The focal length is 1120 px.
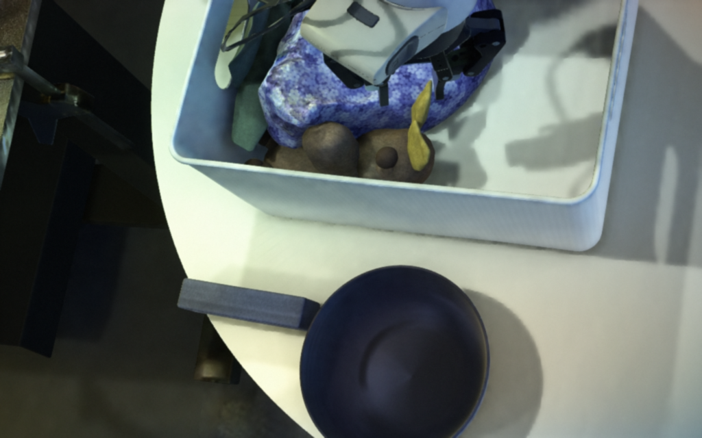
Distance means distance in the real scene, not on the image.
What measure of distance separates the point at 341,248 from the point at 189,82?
0.724ft

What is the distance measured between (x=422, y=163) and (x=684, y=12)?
28.9 cm

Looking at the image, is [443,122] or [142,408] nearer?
[443,122]

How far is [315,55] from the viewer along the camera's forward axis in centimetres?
103.5

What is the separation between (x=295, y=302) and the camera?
1037mm

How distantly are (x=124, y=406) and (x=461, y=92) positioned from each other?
1.111 metres

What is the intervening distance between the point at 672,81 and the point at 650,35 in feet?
0.173

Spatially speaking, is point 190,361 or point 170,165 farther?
point 190,361

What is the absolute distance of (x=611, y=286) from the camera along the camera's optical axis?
3.243 ft

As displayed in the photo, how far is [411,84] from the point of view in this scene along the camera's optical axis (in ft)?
3.441

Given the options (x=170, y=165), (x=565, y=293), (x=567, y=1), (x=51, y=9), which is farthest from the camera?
(x=51, y=9)

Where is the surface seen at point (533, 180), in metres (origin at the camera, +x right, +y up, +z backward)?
(0.169, 0.036, -1.041)

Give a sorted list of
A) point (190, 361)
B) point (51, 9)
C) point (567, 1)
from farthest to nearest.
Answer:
1. point (190, 361)
2. point (51, 9)
3. point (567, 1)

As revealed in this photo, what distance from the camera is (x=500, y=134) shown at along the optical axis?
1.066 metres

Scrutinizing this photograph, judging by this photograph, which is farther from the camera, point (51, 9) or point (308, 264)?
point (51, 9)

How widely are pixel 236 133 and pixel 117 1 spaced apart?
4.293 feet

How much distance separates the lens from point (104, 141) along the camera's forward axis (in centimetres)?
154.2

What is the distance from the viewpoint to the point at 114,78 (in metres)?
1.478

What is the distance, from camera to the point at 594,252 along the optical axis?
100.3 centimetres

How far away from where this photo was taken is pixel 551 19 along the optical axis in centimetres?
108.7

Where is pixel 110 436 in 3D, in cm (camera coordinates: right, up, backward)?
(-41.8, -37.9, -194.4)

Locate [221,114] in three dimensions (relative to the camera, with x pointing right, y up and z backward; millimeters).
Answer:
(-123, 99, -1058)

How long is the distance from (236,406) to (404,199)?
1.026 meters
